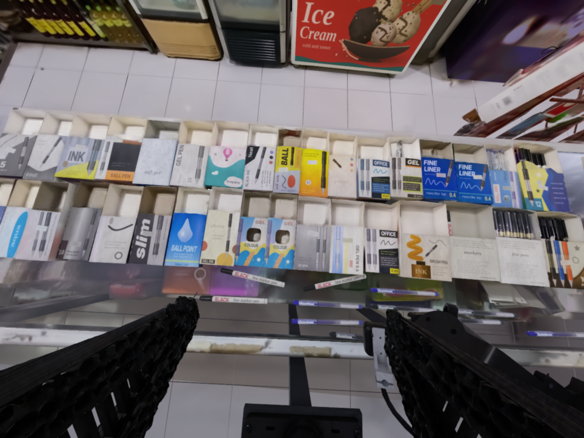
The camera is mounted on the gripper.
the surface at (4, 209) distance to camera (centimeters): 37
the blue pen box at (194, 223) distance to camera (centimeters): 38
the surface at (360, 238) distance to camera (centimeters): 38
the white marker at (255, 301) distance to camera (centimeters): 37
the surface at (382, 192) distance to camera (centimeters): 41
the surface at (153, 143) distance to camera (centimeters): 41
